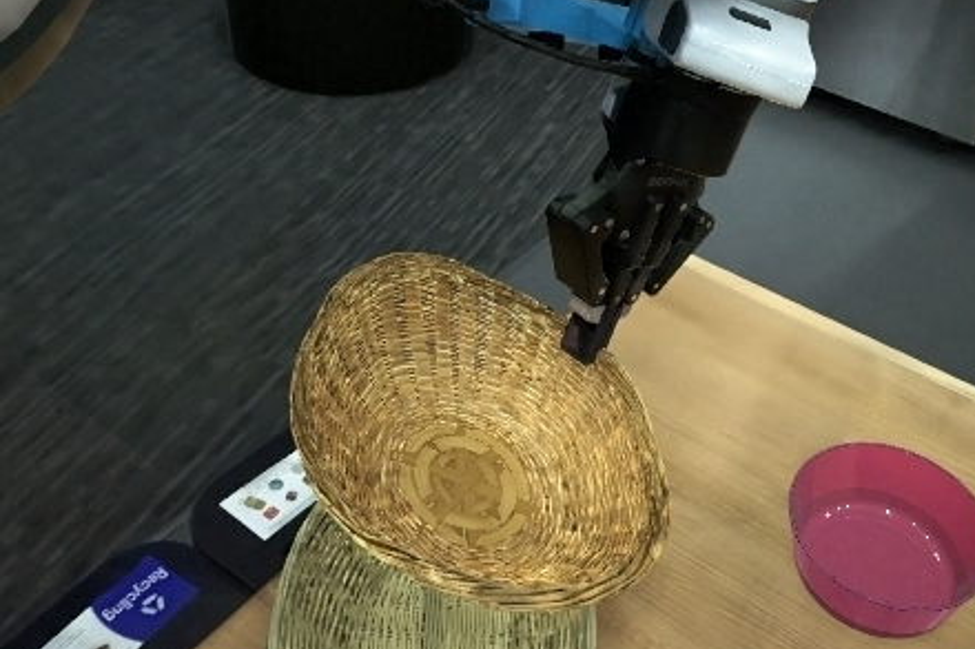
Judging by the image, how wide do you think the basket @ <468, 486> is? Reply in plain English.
Just about 21.0 cm.
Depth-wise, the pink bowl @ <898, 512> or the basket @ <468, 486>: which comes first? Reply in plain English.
The basket is closer.
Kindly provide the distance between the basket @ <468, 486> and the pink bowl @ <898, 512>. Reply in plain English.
Looks like 29.0 cm.
